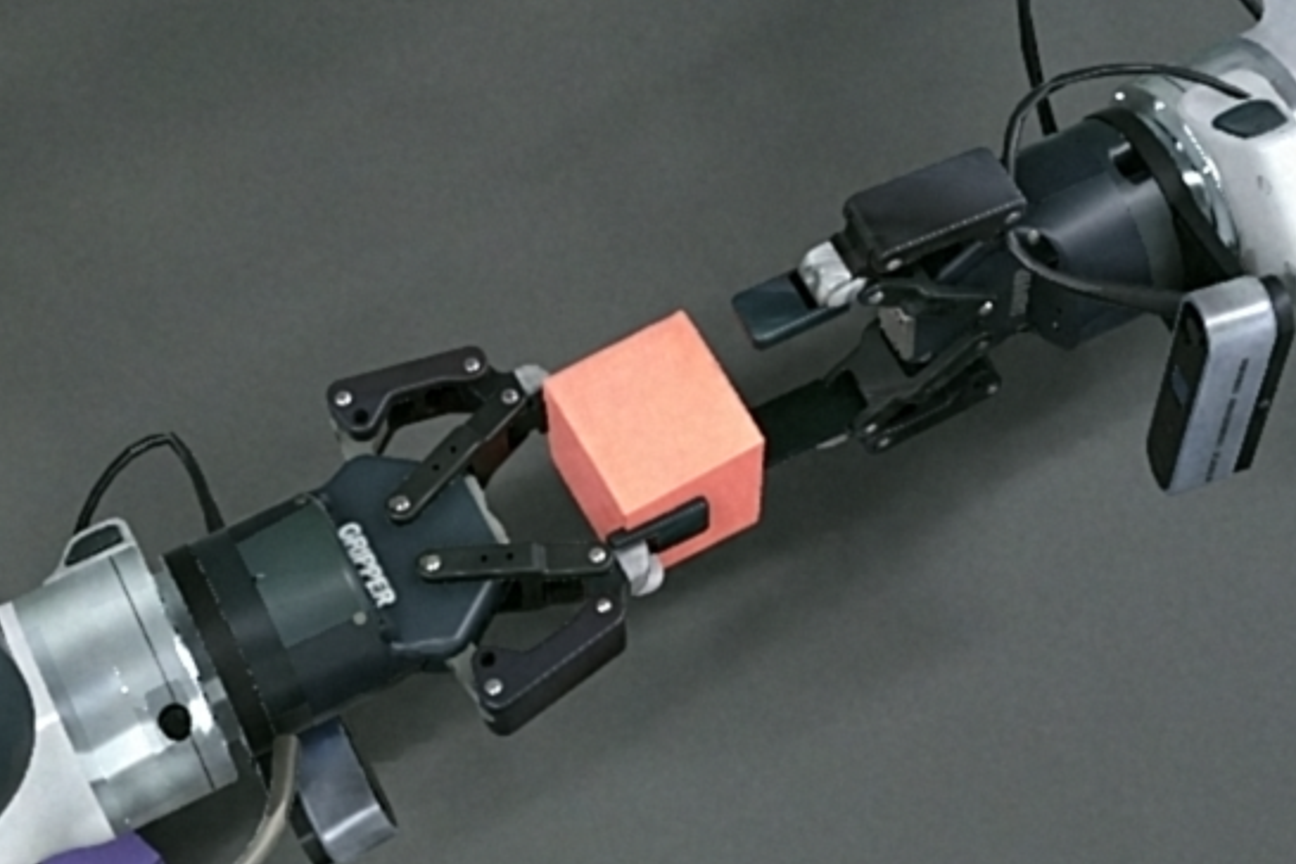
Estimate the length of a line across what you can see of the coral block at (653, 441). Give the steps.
True size ≈ 8.3 cm
Edges: (606, 349), (707, 545)
Size in pixels = √((707 - 606)² + (545 - 349)²) = 220 px
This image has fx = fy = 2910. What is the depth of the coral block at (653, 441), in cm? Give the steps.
Depth = focal length · true size / size in pixels = 2910 · 8.3 / 220 = 109.8 cm
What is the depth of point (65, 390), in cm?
134.1
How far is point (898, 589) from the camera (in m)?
1.27
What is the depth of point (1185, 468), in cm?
105.1
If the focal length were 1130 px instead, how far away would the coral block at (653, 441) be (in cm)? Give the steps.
Depth = focal length · true size / size in pixels = 1130 · 8.3 / 220 = 42.6 cm
